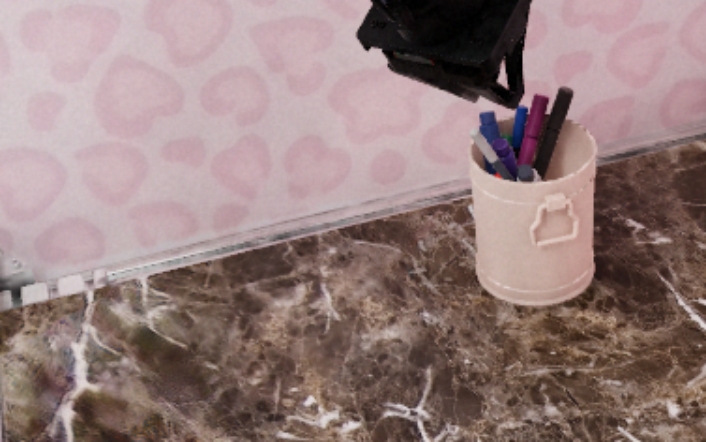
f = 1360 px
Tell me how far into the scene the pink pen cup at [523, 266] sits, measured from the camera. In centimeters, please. around 100.4 cm
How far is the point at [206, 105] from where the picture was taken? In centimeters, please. around 114.1 cm
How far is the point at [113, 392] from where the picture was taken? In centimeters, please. around 99.3 cm
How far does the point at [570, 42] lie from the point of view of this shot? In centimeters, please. around 119.3 cm
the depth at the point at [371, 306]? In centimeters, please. around 104.1 cm
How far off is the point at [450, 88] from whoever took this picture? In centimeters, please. around 91.1 cm
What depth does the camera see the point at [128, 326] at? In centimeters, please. around 105.0 cm
